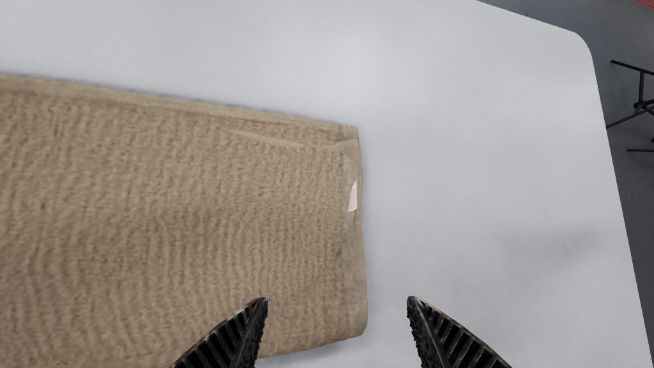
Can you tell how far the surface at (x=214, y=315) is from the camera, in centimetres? 16.9
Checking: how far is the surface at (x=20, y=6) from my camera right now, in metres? 0.177
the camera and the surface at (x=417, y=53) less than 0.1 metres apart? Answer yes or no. no
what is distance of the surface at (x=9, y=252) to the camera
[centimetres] 14.1
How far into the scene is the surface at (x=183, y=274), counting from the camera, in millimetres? 166
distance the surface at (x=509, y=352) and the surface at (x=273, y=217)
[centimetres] 28.0
